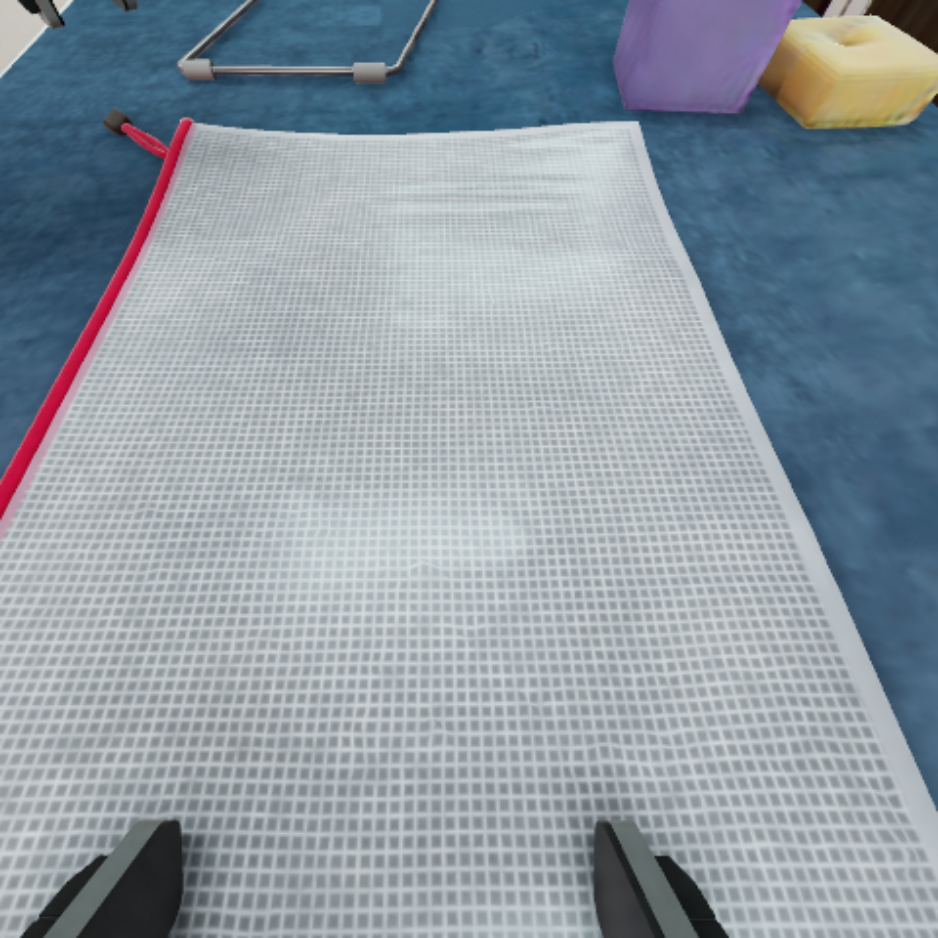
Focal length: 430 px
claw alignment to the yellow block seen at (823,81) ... Right 23 cm, up 29 cm
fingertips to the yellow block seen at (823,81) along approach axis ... 16 cm
